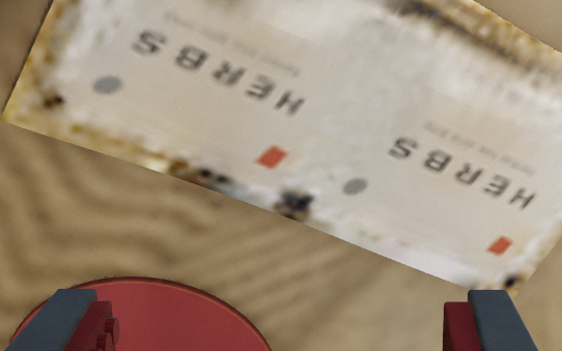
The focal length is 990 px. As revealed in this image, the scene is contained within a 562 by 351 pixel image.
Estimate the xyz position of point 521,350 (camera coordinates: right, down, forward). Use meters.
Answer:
(0.025, 0.019, 0.103)

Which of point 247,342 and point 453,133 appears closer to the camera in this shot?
point 453,133

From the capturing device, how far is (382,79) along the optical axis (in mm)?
262

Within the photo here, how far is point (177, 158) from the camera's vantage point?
280mm

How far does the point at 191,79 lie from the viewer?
10.18 inches

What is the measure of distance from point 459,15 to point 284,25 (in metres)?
0.04

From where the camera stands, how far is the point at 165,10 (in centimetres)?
25.1

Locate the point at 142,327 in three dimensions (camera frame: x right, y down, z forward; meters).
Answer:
(-0.043, 0.048, 0.313)

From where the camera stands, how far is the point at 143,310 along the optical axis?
1.016 ft

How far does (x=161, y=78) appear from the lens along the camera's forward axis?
260 millimetres

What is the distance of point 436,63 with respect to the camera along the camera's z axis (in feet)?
0.85

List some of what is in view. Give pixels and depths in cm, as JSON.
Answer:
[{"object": "white rectangular packet", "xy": [347, 122], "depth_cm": 26.9}]

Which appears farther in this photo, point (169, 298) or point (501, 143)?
point (169, 298)

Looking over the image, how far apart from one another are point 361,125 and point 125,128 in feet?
0.21

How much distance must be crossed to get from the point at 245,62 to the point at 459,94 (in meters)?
0.06

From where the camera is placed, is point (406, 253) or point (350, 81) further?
point (406, 253)

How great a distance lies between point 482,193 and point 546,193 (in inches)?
0.75

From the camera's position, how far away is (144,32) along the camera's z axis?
254 mm
